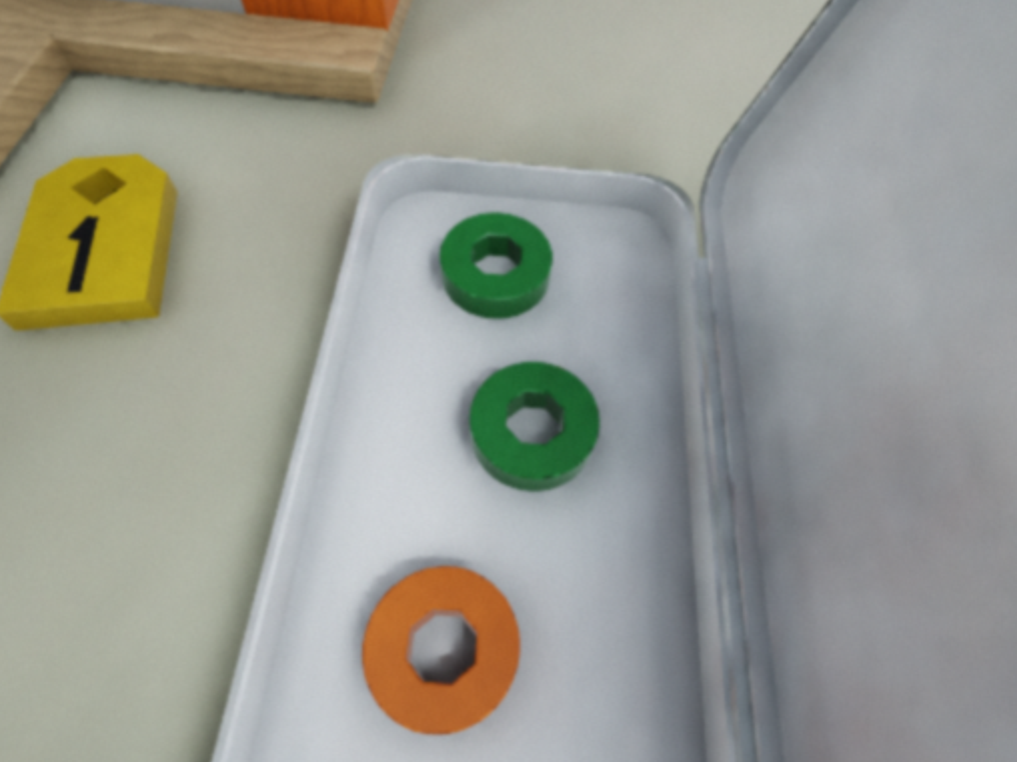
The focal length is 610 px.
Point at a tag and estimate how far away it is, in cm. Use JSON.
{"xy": [97, 247], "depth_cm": 16.6}
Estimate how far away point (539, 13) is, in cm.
24.7
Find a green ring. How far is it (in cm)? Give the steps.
Location: (517, 385)
Edge pixels: (470, 427), (600, 427)
Size in the image = 600 − 470 = 130 px
Actual size ≈ 2.9 cm
Depth = focal length × actual size / size in the image = 610 × 2.9 / 130 = 13.6 cm
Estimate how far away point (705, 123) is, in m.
0.22
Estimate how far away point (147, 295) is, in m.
0.16
